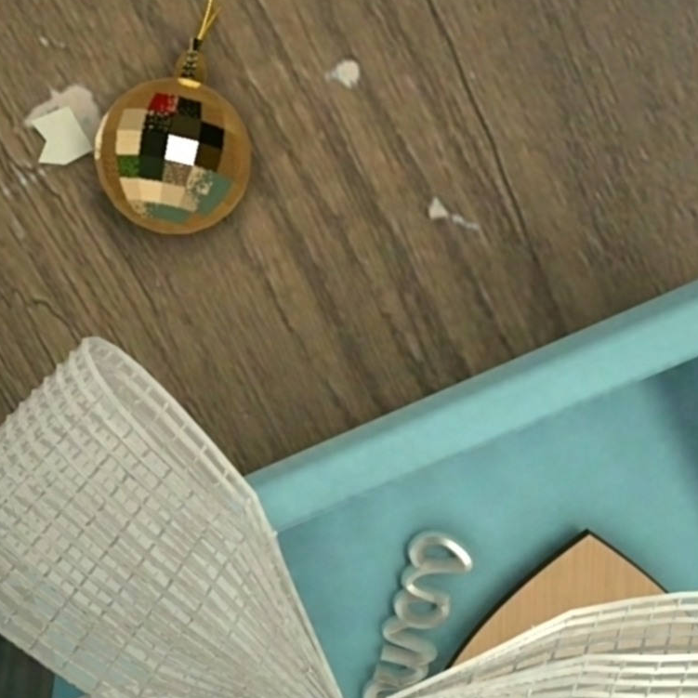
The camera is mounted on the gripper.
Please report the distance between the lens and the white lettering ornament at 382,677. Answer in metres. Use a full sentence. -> The white lettering ornament at 382,677 sits 0.241m from the camera.
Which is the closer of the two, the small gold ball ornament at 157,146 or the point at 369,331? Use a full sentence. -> Checking the small gold ball ornament at 157,146 against the point at 369,331, the one with less depth is the small gold ball ornament at 157,146.
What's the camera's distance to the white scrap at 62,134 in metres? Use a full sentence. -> The distance from the camera to the white scrap at 62,134 is 0.221m.
